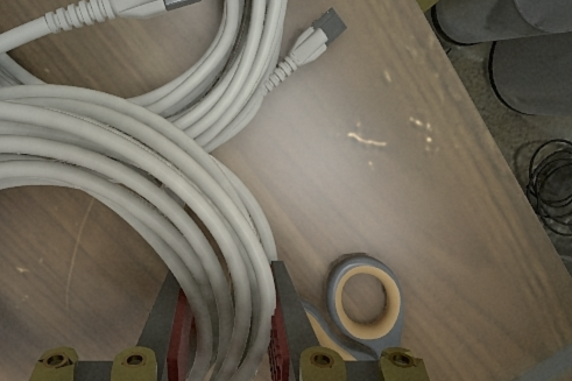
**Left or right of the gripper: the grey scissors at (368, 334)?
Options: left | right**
right

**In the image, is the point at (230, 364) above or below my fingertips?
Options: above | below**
below

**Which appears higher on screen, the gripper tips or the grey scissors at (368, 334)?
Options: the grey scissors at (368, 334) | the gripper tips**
the gripper tips

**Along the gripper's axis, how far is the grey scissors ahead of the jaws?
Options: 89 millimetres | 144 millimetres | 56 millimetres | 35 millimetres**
56 millimetres

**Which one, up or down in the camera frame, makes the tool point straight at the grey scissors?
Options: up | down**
down

